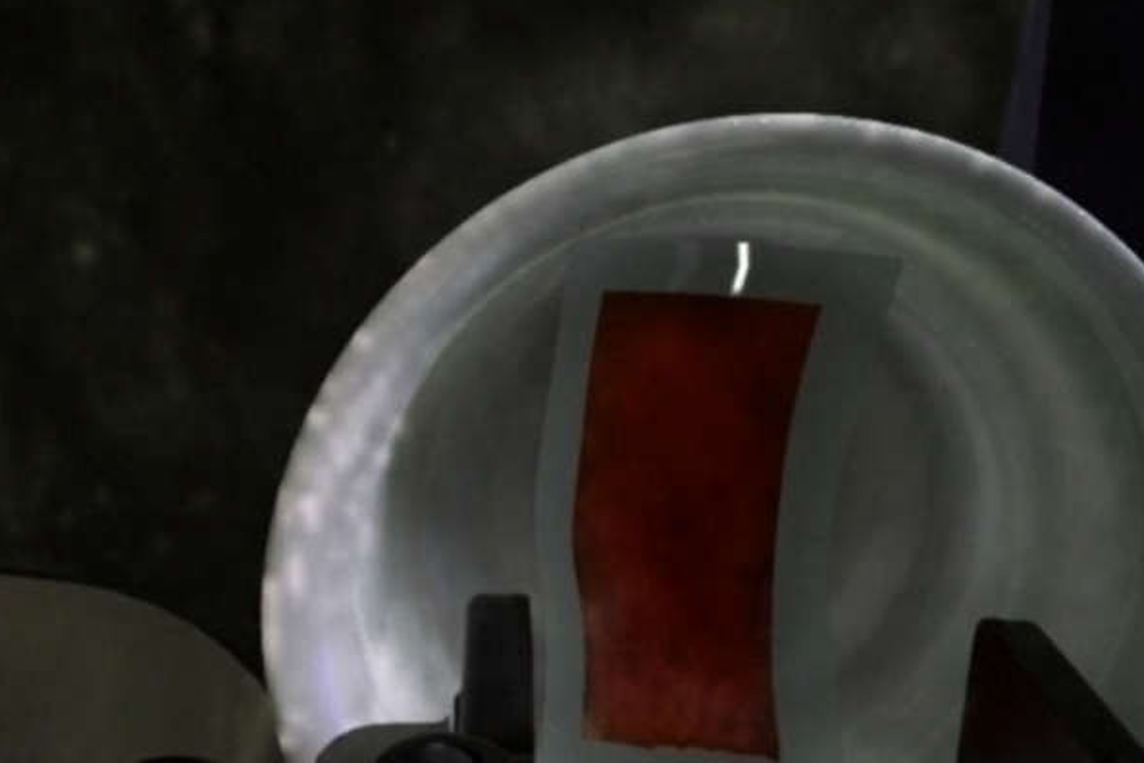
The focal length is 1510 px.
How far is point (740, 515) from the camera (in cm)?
21.6
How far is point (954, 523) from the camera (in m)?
0.222
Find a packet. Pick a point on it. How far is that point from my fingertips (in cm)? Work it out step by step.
Where the fingertips would meet: at (741, 679), depth: about 16.8 cm
Packet: at (671, 629), depth: about 21.9 cm
Forward = object depth - fingertip depth = 21.9 - 16.8 = 5.1 cm
Right of the fingertips: about -0.3 cm
Down from the fingertips: about 0.5 cm
Straight-line distance = sqrt(forward^2 + right^2 + down^2) = sqrt(5.1^2 + (-0.3)^2 + 0.5^2) = 5.1 cm
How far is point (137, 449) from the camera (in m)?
0.220
